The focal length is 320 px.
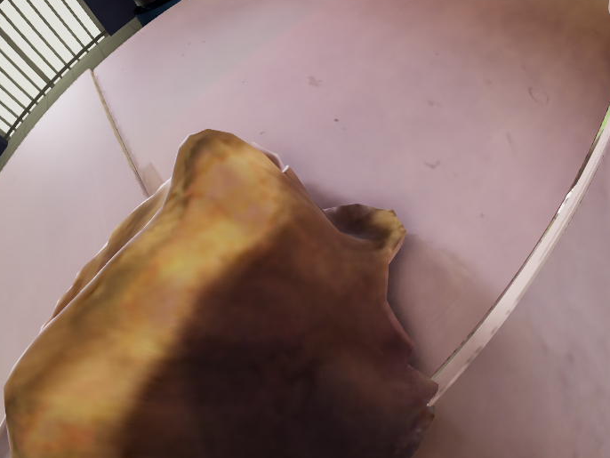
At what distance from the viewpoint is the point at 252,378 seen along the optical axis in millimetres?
63

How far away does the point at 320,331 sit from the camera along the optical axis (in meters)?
0.076

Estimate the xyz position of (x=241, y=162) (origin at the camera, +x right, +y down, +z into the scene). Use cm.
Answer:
(-1.3, -1.3, 6.2)

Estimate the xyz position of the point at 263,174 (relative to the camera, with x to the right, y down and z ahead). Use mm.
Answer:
(-9, -11, 66)

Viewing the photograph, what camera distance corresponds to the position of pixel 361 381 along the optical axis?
64mm

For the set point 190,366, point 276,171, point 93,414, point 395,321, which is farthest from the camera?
point 395,321

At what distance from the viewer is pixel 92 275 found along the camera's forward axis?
0.080 m

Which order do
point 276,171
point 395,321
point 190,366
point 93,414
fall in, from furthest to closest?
point 395,321 → point 276,171 → point 190,366 → point 93,414

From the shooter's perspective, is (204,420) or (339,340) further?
(339,340)

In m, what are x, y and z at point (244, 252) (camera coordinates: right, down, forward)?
(-0.012, 0.005, 0.063)

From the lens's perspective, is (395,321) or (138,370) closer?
(138,370)

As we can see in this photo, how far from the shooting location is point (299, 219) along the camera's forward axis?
2.80 inches

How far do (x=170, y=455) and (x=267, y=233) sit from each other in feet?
0.157

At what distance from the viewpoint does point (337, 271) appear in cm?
8.0

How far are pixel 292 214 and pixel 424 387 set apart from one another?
0.048 meters

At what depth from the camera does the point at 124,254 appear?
4.7 centimetres

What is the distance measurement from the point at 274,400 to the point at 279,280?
27 mm

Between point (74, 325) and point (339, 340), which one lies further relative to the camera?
point (339, 340)

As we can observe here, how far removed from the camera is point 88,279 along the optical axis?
0.079 m

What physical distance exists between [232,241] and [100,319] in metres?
0.030

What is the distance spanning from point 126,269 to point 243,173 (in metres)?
0.029

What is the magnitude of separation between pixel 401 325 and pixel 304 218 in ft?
0.164

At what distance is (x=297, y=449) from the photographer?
0.051 meters
